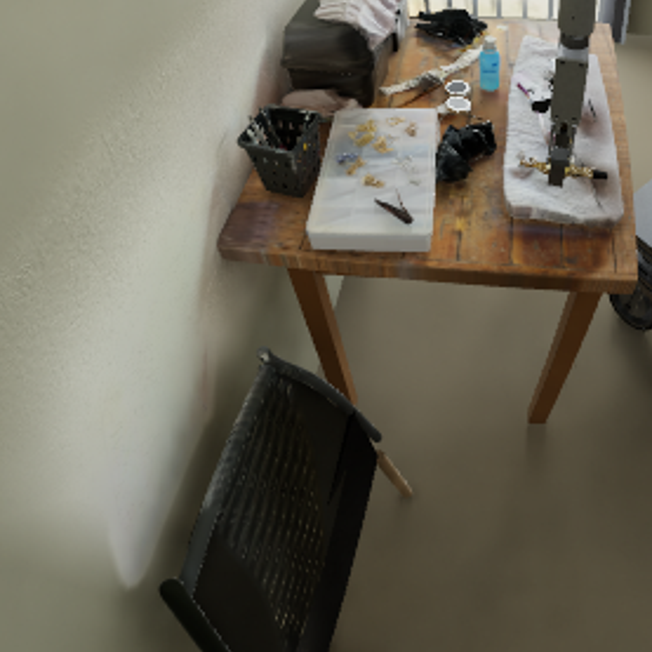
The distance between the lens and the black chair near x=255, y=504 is 31.0 inches.
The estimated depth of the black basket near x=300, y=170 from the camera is 32.8 inches.
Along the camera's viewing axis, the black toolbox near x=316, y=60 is 35.8 inches out.
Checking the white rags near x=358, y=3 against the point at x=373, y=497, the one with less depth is the white rags near x=358, y=3.
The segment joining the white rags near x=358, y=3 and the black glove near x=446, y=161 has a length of 13.4 inches.
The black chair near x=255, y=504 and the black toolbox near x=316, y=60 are 29.7 inches apart.
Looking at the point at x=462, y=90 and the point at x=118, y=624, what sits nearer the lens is the point at x=118, y=624.
